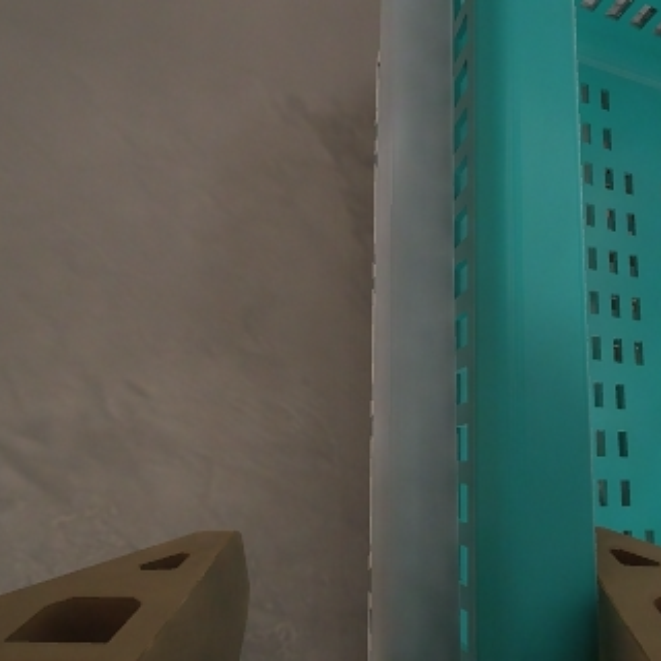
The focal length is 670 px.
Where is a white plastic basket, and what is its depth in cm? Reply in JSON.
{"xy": [412, 224], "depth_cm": 10.7}
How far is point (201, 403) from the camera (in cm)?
19.2
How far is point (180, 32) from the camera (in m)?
0.214
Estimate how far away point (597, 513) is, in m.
0.204
